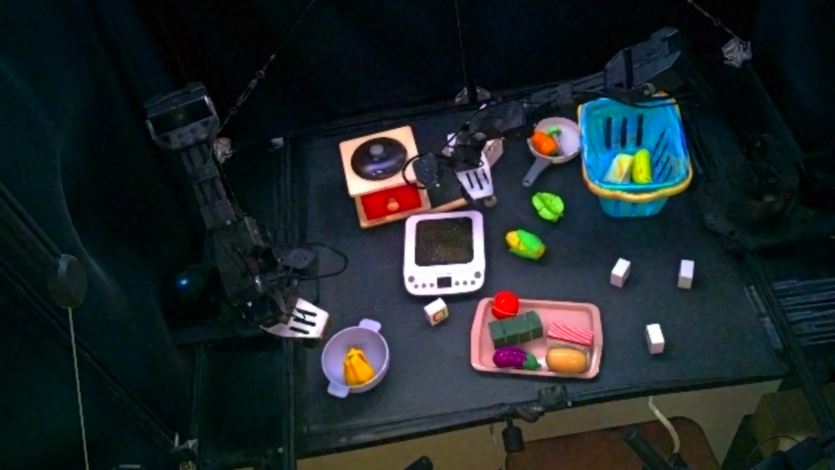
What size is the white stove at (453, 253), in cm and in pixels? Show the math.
Actual span ~ 15.2 cm
Endpoints: (404, 255), (483, 252)
Apparent span = sqrt((483 - 404)**2 + (255 - 252)**2) = 79 px
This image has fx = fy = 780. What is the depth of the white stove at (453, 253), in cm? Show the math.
Distance from the camera = focal length * actual span / apparent span = 780 * 15.2 / 79 = 150.1 cm
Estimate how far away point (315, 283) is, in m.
1.49
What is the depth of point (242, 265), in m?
1.12
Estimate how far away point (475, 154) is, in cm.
140.0
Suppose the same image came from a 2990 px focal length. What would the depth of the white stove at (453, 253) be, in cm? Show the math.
Distance from the camera = focal length * actual span / apparent span = 2990 * 15.2 / 79 = 575.3 cm
